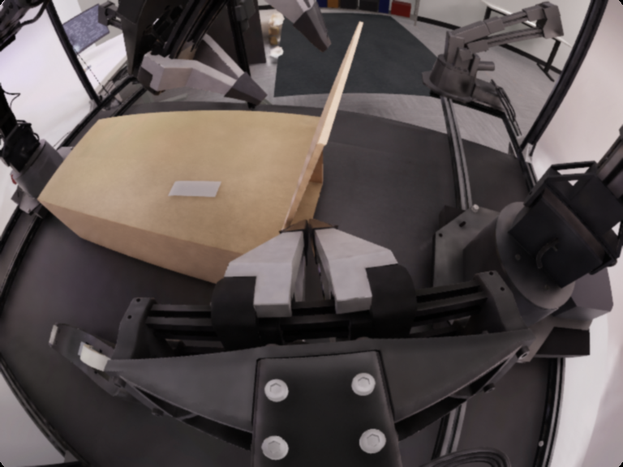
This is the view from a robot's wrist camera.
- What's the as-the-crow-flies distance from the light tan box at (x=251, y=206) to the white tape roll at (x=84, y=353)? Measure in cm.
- approximately 26.8 cm
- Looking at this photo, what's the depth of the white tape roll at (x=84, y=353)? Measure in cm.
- approximately 20.8 cm
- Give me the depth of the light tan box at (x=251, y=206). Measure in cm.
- approximately 22.7 cm
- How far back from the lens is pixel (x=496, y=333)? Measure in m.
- approximately 0.065 m
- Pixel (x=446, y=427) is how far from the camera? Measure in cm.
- approximately 20.6 cm
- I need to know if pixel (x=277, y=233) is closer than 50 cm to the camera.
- yes
